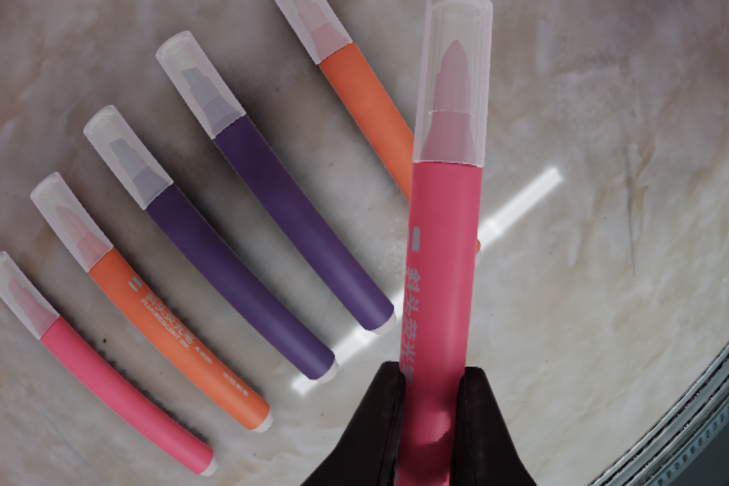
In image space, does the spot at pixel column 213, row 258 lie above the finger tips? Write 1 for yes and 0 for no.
1.
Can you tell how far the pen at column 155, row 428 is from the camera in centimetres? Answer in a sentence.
It's about 14.6 cm away.
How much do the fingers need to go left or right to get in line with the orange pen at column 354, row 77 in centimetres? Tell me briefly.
2.9 cm left, roughly.
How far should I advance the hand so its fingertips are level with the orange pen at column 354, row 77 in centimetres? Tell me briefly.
7.8 cm.
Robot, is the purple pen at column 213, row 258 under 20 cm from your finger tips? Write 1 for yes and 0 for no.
1
